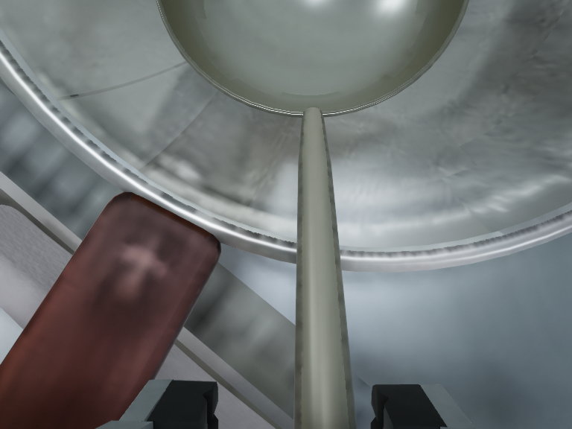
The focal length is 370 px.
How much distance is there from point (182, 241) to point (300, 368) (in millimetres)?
53

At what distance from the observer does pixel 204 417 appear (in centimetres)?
7.1

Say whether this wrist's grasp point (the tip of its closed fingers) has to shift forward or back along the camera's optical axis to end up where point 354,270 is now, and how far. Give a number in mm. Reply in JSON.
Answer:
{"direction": "forward", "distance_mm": 39}

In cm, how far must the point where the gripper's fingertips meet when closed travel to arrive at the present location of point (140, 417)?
3.5

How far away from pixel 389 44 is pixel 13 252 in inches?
7.10

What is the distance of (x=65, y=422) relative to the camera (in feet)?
0.33

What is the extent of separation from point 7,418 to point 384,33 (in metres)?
0.20

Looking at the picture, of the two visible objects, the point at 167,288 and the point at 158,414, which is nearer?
the point at 158,414

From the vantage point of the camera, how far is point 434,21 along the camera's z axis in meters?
0.16

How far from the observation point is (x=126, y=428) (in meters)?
0.06

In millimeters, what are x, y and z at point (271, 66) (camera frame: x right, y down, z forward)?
(-7, -70, 176)

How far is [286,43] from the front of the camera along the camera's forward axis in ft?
0.60

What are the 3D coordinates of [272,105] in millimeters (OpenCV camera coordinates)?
(-5, -44, 151)

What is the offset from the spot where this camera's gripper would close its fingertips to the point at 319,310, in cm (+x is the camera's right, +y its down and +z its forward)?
(0.7, -1.9, 1.3)

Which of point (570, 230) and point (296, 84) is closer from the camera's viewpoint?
point (570, 230)

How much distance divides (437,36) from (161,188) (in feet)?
0.41

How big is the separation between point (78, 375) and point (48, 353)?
10 millimetres

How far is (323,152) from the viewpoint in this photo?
130mm

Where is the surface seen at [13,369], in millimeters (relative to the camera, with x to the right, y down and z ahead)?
(-75, 42, 102)

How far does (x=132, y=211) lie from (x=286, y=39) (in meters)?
0.12

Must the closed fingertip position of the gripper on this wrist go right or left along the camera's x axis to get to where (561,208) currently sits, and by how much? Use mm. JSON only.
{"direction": "right", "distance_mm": 90}

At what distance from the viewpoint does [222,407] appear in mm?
153

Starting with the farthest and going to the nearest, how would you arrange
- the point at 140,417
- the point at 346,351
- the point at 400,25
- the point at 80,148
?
the point at 400,25 → the point at 80,148 → the point at 346,351 → the point at 140,417

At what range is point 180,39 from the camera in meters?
0.15

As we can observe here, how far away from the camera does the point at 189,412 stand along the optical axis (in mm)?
69

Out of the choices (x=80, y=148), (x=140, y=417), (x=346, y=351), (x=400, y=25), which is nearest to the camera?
(x=140, y=417)

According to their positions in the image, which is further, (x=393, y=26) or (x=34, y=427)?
(x=393, y=26)
